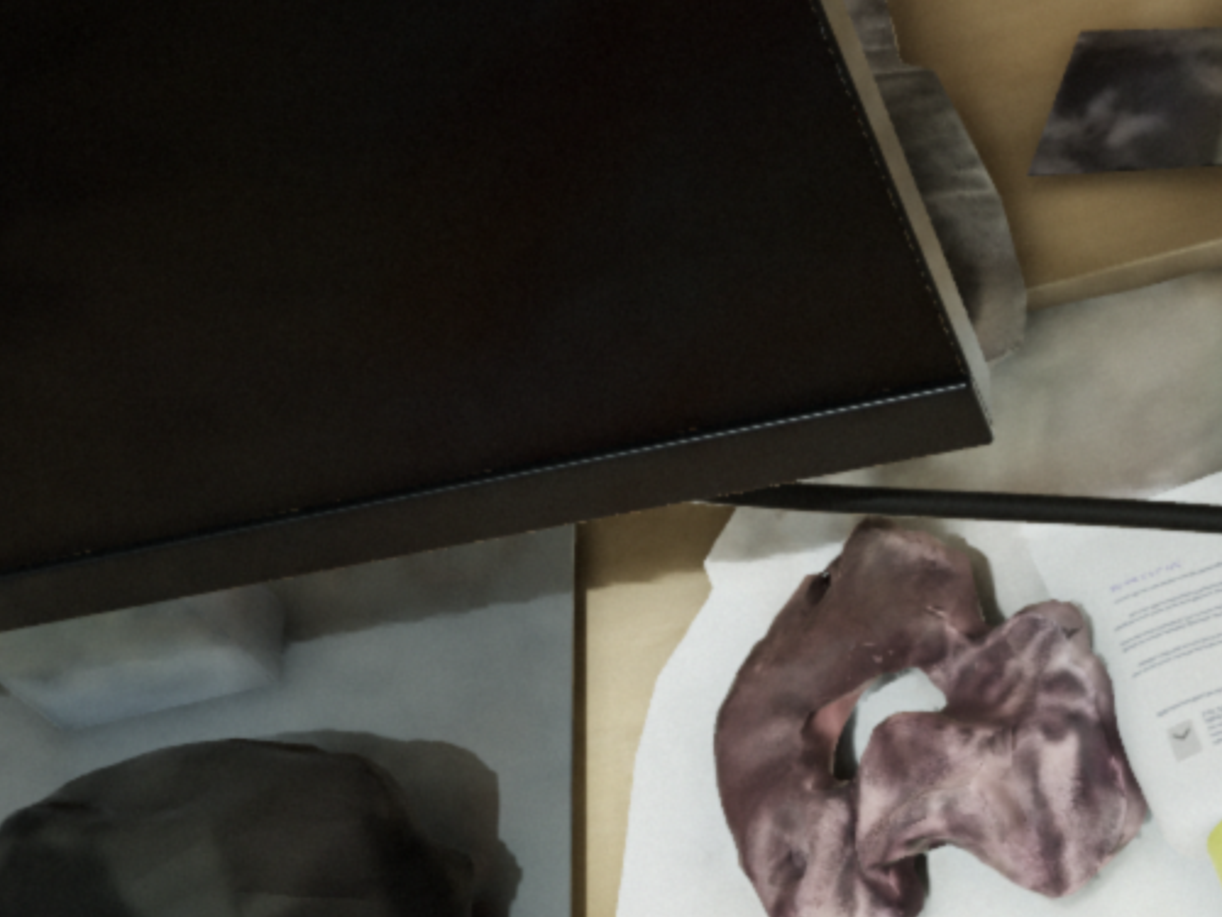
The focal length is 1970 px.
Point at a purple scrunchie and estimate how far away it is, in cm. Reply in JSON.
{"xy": [956, 771], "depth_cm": 42.6}
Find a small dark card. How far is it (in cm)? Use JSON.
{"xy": [1127, 86], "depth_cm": 53.8}
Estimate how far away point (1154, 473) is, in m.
0.482
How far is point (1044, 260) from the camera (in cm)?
51.8
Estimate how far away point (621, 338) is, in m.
0.294
